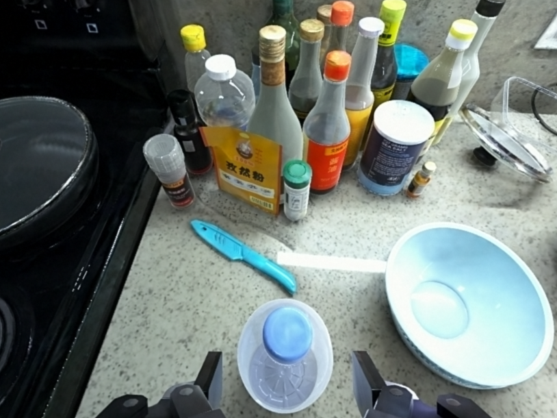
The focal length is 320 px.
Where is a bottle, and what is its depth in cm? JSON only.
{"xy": [441, 70], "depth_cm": 44.4}
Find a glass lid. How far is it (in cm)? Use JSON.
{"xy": [36, 160], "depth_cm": 42.0}
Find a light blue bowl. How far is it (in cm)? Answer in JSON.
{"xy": [470, 288], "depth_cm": 44.4}
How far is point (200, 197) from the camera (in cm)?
55.4
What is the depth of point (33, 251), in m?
0.441
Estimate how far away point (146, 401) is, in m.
0.117
